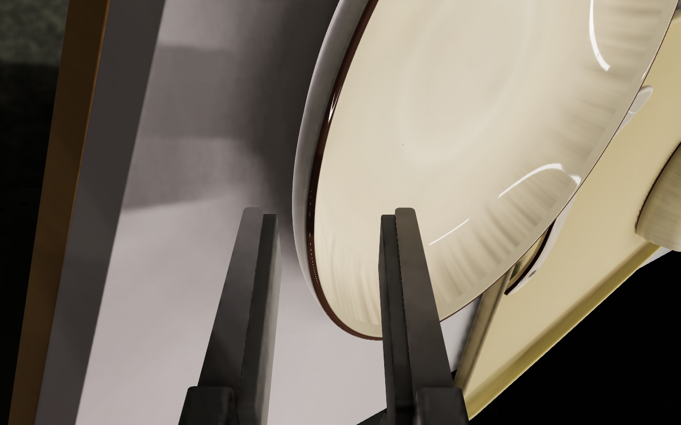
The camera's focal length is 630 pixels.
Would you say pixel (490,305) sits under 0.2 m away from the camera? Answer yes or no.
Answer:
No.
Let me check the distance from pixel (229,343) to pixel (490,305).
Answer:
Roughly 0.250 m.
Please estimate how far pixel (313,126) lies from pixel (670,262).
Answer:
Roughly 1.796 m.
What's the camera's distance to pixel (670,262)?
Answer:
Roughly 1.687 m.
Range to pixel (527,364)?
Answer:
Roughly 0.463 m.
Give me the depth of pixel (229,343).
Answer:
Roughly 0.111 m.
How far is pixel (30,315) from pixel (527,364)?
Answer:
Roughly 0.371 m.
What distance is pixel (30,315) from the camera at?
Answer:
Roughly 0.180 m.
